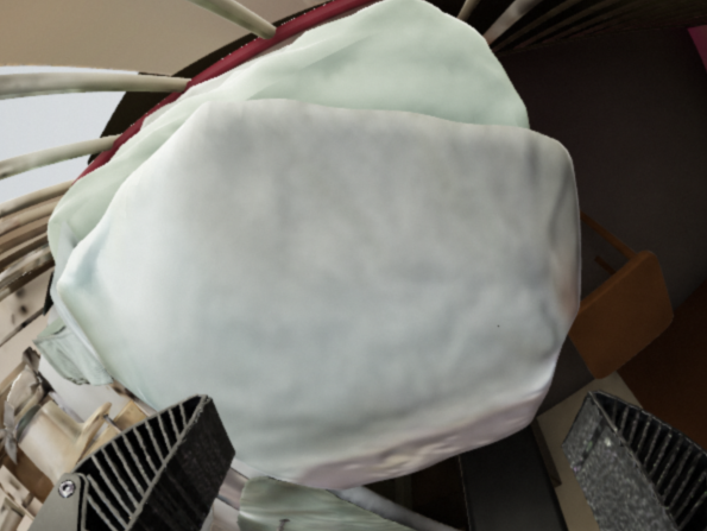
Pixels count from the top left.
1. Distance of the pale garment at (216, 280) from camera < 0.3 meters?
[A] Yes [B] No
[A] Yes
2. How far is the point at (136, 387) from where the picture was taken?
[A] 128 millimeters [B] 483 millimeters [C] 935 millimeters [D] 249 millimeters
[D] 249 millimeters
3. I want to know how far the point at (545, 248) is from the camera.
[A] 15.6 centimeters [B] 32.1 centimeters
[A] 15.6 centimeters
